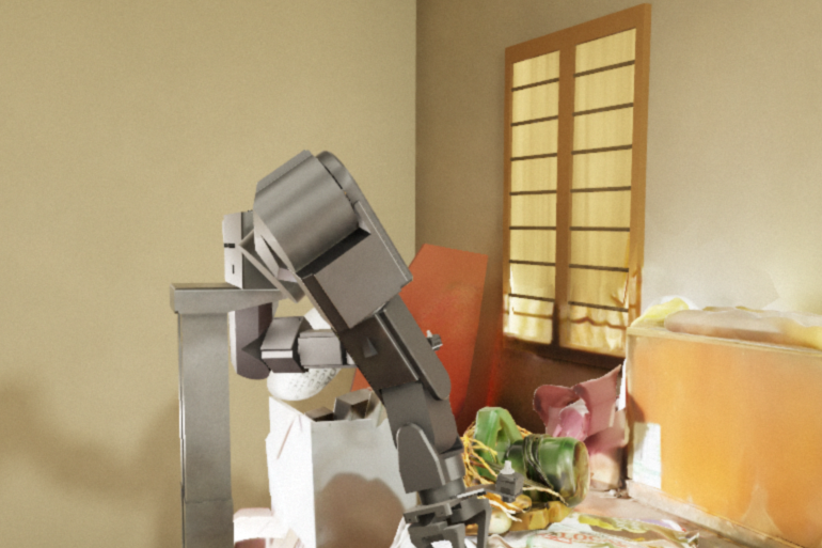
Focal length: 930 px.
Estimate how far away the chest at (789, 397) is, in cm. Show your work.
Physical size ≈ 41.0 cm
Endpoints: (775, 535), (798, 310)
Size in the image = √((798 - 775)² + (535 - 310)²) = 226 px
Depth = focal length × physical size / size in the image = 930 × 41.0 / 226 = 168.7 cm
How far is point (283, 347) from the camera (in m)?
1.94
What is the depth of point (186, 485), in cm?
147.6
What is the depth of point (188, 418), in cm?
146.4
